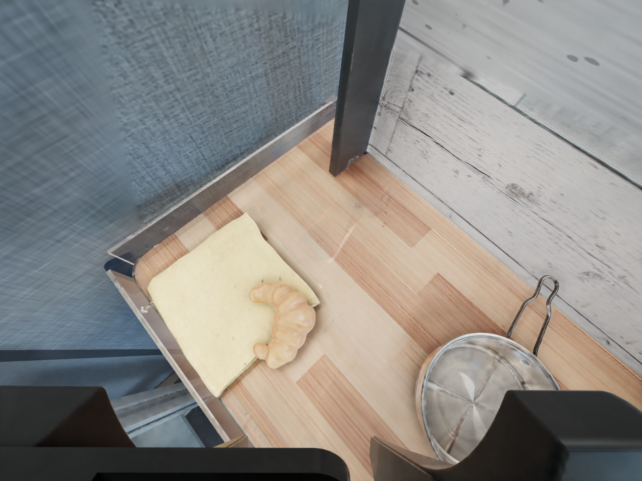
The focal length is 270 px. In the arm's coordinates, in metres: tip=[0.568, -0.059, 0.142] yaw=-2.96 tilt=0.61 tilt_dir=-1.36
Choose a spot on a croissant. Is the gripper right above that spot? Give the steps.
Croissant: pixel (294, 329)
Going straight down, the gripper lands at: (312, 411)
Offset right in the picture ≈ -0.014 m
Offset up in the picture ≈ 0.056 m
Picture right, in the arm's axes = (cos(yaw), sin(yaw)) = (cos(-2.96), sin(-2.96)) = (-0.984, -0.181)
Picture up, in the arm's axes = (-sin(yaw), cos(yaw)) = (0.181, -0.984)
Move = offset right × picture right + offset up × picture up = -0.014 × (-0.984, -0.181) + 0.056 × (0.181, -0.984) = (0.024, -0.053) m
New position = tip + move = (0.568, -0.059) + (0.024, -0.053) = (0.592, -0.112) m
Length of the move = √(0.024² + (-0.053)²) = 0.058 m
Lined up (within 0.02 m)? 0.058 ≥ 0.02, so no
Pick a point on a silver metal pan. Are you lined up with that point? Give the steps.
Silver metal pan: pixel (454, 384)
Going straight down, the gripper lands at: (312, 411)
Offset right in the picture ≈ 0.107 m
Offset up in the picture ≈ 0.020 m
Picture right, in the arm's axes = (cos(yaw), sin(yaw)) = (cos(-2.96), sin(-2.96)) = (-0.984, -0.181)
Picture up, in the arm's axes = (-sin(yaw), cos(yaw)) = (0.181, -0.984)
Move = offset right × picture right + offset up × picture up = 0.107 × (-0.984, -0.181) + 0.020 × (0.181, -0.984) = (-0.102, -0.039) m
New position = tip + move = (0.568, -0.059) + (-0.102, -0.039) = (0.466, -0.098) m
Length of the move = √((-0.102)² + (-0.039)²) = 0.109 m
Lined up (within 0.02 m)? 0.109 ≥ 0.02, so no
